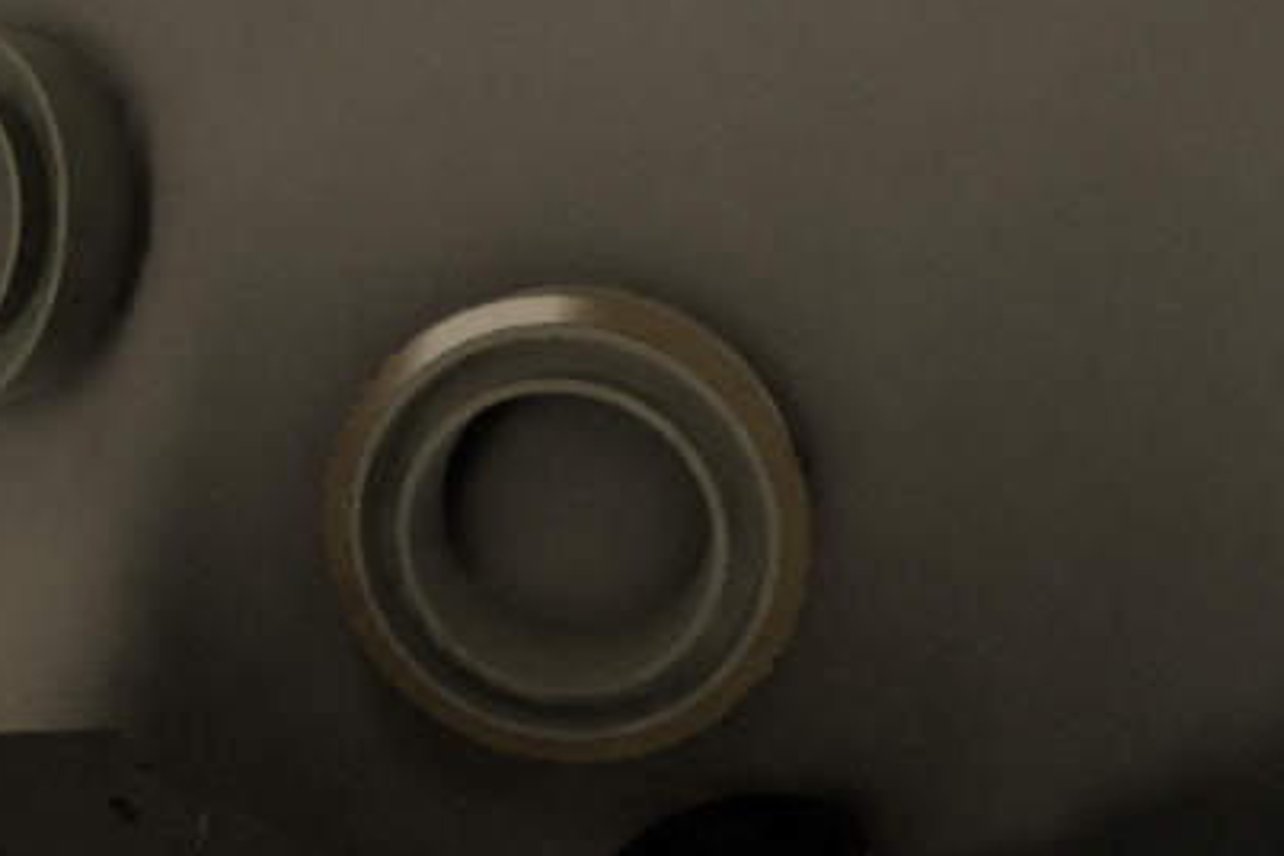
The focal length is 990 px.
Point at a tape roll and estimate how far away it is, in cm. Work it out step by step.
Pixel: (368, 560)
Edge pixels: (492, 300), (643, 753)
Size in pixels = √((643 - 492)² + (753 - 300)²) = 478 px
Actual size ≈ 4.0 cm
Depth = focal length × actual size / size in pixels = 990 × 4.0 / 478 = 8.3 cm
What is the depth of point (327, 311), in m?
0.087
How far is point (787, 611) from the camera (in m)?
0.079
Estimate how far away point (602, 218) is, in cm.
8.5
